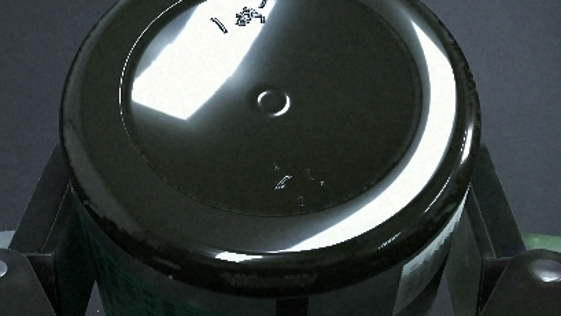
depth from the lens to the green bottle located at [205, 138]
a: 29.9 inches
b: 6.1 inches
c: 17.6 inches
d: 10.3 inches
b

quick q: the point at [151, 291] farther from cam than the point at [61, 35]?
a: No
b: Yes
a

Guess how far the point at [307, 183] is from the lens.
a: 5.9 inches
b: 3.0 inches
a

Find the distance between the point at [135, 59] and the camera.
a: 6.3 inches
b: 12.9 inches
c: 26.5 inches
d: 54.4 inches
a

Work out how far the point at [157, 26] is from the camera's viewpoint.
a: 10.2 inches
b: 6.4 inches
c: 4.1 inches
b

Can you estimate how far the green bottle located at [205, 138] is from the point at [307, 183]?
0.7 inches

